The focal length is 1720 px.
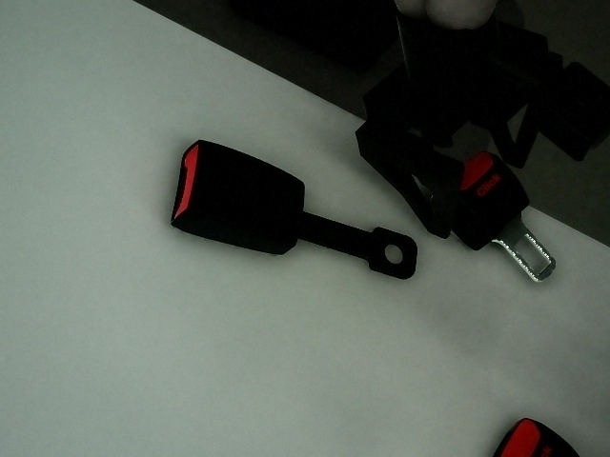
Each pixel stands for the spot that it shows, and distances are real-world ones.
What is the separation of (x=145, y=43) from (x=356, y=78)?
70.7 cm

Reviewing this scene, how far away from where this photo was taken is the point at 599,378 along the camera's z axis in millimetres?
1089

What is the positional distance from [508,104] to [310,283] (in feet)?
0.525

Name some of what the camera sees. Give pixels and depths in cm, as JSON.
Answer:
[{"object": "black buckle extender", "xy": [479, 198], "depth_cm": 106.8}, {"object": "black seat belt buckle", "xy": [265, 198], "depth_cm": 101.6}]

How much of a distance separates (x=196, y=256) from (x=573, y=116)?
0.237 metres

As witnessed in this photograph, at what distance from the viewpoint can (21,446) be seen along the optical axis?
0.943 meters

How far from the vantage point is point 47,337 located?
0.970 metres

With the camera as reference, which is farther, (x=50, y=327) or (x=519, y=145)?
(x=519, y=145)

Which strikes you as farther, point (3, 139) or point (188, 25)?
point (188, 25)

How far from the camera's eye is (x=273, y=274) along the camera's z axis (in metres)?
1.034

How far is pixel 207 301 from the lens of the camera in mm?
1012

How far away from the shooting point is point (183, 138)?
104.5 cm

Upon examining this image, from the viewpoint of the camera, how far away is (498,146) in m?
1.098

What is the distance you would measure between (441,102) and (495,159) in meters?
0.101

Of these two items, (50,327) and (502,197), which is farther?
(502,197)

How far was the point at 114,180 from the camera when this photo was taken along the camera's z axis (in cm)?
101.9

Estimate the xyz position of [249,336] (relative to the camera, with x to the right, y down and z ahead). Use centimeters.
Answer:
(-3.3, 6.4, 101.4)

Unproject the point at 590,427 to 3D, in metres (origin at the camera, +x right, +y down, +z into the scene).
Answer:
(0.178, 0.124, 1.074)
